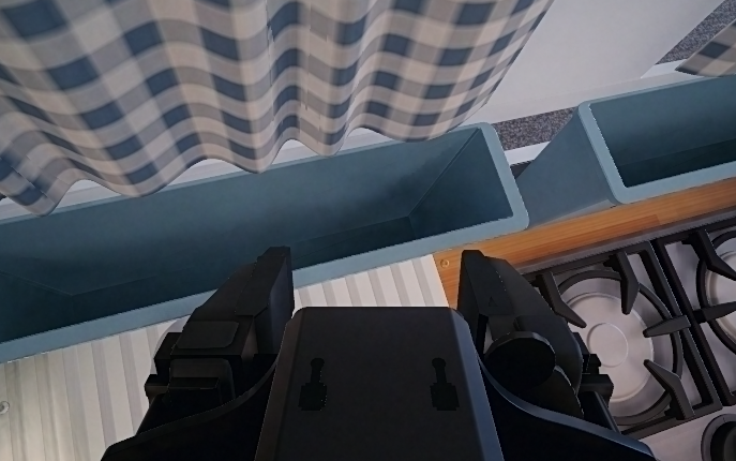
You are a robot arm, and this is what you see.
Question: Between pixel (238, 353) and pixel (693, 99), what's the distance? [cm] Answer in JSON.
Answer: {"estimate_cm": 30.7}

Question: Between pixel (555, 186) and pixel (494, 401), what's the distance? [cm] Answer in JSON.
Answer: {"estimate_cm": 24.9}

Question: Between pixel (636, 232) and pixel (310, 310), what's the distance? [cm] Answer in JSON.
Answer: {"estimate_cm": 43.0}

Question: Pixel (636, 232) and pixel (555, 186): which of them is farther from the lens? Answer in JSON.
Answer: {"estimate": "pixel (636, 232)"}

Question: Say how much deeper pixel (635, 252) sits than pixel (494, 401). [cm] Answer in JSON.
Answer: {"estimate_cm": 33.2}

